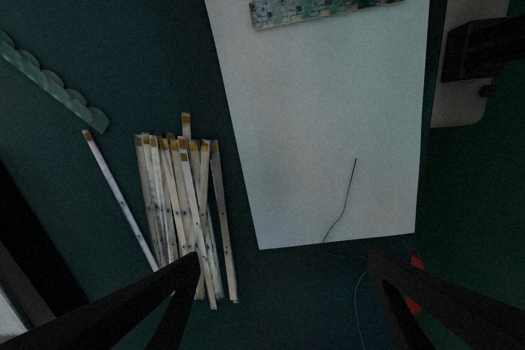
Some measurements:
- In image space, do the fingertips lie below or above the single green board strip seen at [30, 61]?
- In the image, the fingertips are below the single green board strip seen at [30, 61].
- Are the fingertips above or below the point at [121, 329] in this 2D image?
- In the 2D image, the fingertips are above the point at [121, 329].
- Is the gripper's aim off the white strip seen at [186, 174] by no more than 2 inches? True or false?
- False.
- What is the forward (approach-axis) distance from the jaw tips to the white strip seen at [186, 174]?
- Close to 5.1 inches.
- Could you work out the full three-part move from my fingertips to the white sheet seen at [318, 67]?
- 1.5 inches right, 4.5 inches up and 5.6 inches forward, gripper frame.
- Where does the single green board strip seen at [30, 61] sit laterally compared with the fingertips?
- 10.1 inches left, more or less.
